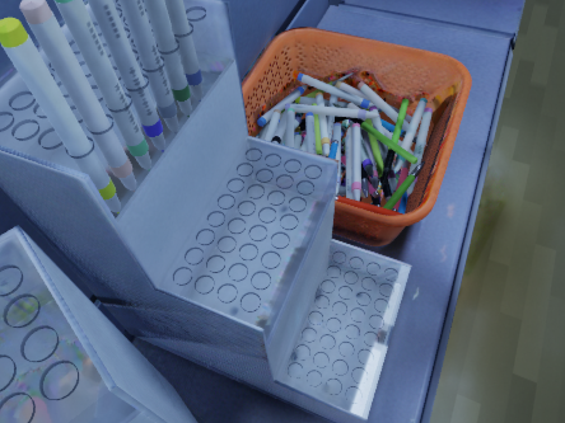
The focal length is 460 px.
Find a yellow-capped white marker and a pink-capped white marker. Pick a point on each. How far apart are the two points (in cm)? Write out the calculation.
Yellow-capped white marker: pixel (42, 78), depth: about 18.4 cm
Pink-capped white marker: pixel (82, 89), depth: about 20.8 cm
Offset in the image plane: about 0.6 cm
Depth offset = 20.8 - 18.4 = 2.4 cm
Distance = sqrt(offset in the image plane^2 + depth offset^2) = sqrt(0.6^2 + 2.4^2) = 2.5 cm
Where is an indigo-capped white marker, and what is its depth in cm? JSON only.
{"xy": [120, 55], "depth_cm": 22.7}
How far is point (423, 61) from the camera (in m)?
0.560
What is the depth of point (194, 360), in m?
0.448
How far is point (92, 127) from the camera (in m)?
0.226
